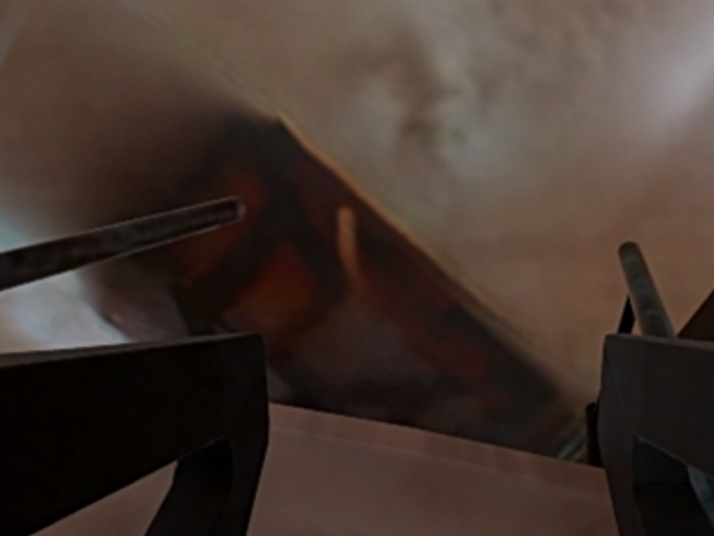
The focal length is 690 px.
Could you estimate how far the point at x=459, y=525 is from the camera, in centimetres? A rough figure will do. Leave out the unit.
24
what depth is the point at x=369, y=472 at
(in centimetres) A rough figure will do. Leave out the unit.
24
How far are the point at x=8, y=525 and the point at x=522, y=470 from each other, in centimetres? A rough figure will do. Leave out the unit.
22
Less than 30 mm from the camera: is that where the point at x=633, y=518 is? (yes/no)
no
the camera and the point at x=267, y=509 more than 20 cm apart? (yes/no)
yes
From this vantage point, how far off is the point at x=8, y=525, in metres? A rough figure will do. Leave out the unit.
0.04
